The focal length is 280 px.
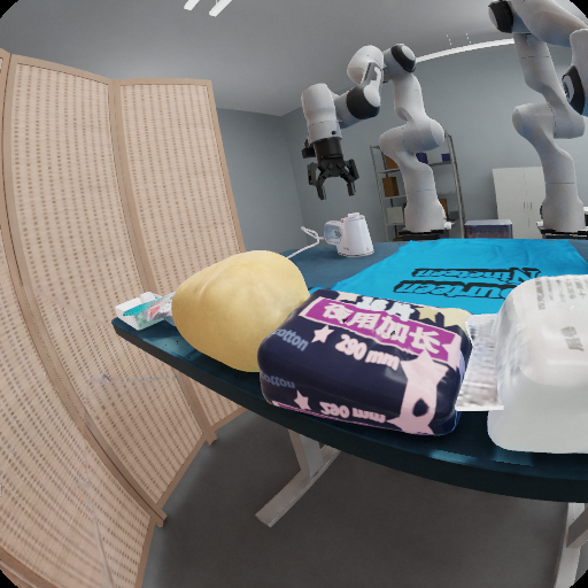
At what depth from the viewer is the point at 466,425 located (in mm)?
135

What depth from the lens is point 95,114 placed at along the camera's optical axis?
2.229 feet

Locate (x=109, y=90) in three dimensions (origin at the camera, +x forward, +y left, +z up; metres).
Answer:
(0.714, 0.728, 0.805)

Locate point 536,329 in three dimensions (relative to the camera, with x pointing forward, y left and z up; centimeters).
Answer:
(9.3, -11.2, -1.6)

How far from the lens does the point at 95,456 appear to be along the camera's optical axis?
57.9cm

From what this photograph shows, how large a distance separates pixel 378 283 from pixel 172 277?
34.20 inches

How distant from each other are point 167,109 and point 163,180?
33.7 centimetres

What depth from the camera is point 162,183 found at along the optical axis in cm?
96.5

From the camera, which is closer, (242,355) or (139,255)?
(242,355)

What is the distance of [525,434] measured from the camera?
8.4cm

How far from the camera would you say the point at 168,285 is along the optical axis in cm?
102.8

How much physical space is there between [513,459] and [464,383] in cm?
6.0

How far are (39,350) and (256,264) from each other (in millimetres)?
707

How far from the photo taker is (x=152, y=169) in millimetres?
926

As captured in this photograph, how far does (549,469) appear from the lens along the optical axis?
80 millimetres

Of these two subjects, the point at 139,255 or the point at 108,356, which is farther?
the point at 139,255

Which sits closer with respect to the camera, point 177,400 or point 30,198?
point 30,198

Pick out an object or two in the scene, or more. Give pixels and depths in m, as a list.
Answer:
- white steamer (360, 233): 0.668 m
